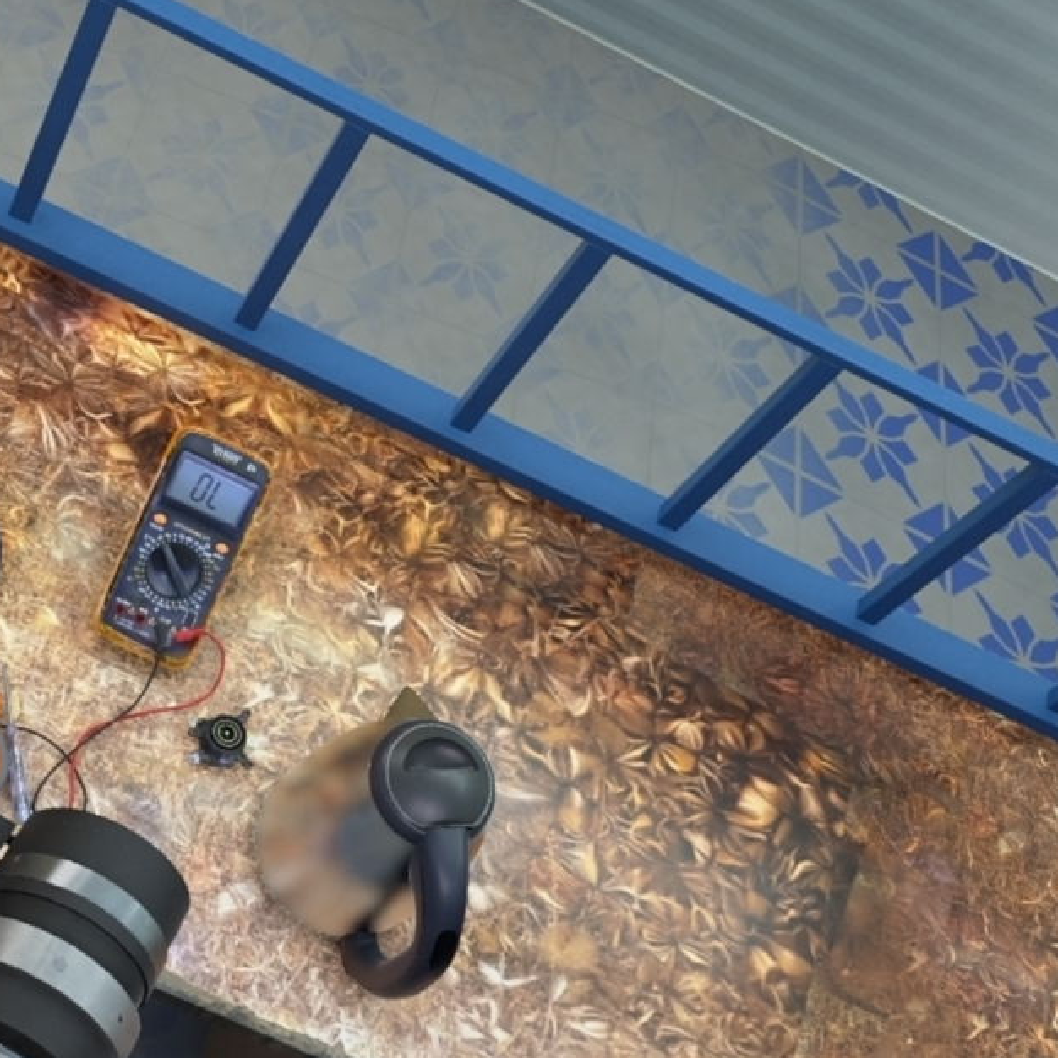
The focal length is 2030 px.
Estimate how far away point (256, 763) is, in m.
1.67
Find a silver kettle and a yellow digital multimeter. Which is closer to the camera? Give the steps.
Silver kettle: pixel (374, 786), depth ~ 146.5 cm
Yellow digital multimeter: pixel (163, 546), depth ~ 163.4 cm
Comparison: 146.5 < 163.4
Closer: silver kettle
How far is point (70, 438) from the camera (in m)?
1.73
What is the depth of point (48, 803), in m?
1.58
